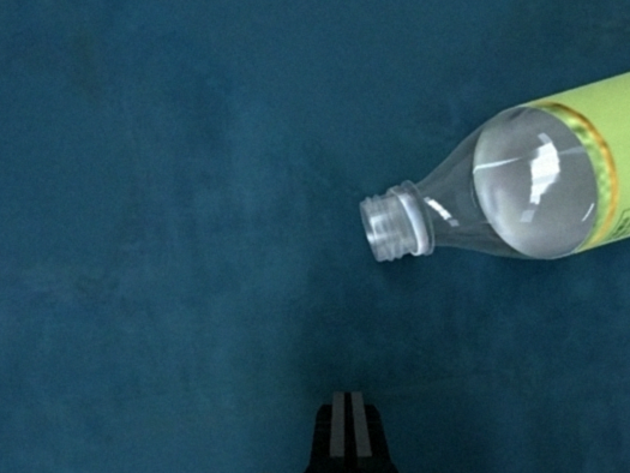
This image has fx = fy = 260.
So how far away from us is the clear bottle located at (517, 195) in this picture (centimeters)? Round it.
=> 7 cm
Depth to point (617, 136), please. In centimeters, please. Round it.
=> 6 cm
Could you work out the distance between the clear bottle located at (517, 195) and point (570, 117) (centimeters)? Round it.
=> 3 cm
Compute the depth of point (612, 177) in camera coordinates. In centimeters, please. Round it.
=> 6 cm
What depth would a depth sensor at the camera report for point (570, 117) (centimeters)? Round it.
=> 7 cm
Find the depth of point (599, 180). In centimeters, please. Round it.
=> 6 cm
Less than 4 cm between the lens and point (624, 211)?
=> no
